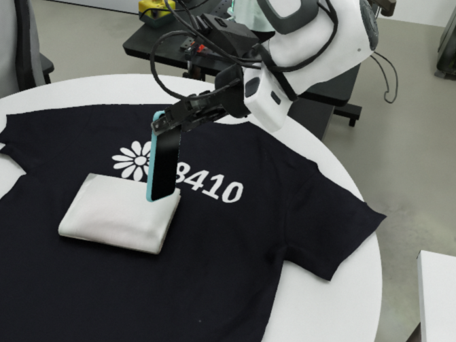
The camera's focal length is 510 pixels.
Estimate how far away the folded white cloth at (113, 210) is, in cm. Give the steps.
Actual span ≈ 17.1 cm
Edge pixels: (72, 202), (171, 222)
Span in pixels = √((171 - 72)² + (222 - 202)²) = 101 px
Depth = focal length × actual span / span in pixels = 510 × 17.1 / 101 = 86.3 cm
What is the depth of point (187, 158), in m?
1.005
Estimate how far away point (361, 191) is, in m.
1.980
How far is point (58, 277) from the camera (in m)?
0.786
